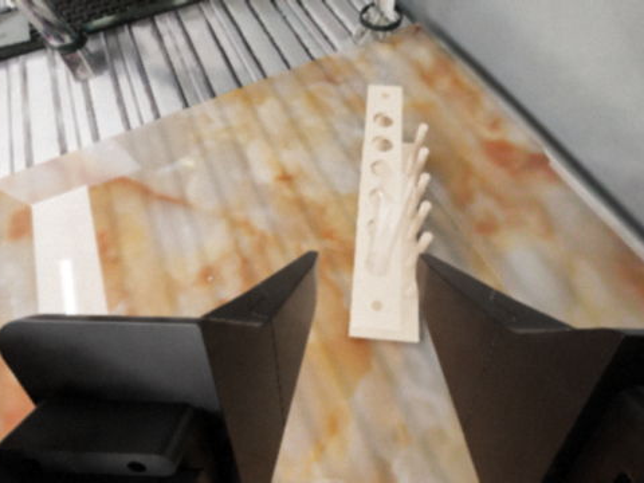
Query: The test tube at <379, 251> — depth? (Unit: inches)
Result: 6.7 inches
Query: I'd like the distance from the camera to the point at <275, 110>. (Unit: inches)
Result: 15.6 inches
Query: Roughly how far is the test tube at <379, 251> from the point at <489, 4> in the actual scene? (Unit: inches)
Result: 15.5 inches
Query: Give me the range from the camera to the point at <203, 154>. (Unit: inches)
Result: 14.7 inches
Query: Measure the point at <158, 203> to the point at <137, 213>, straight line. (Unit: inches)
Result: 1.0 inches
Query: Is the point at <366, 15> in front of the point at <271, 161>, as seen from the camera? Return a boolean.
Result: false
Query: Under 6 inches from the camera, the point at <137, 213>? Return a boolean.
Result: false
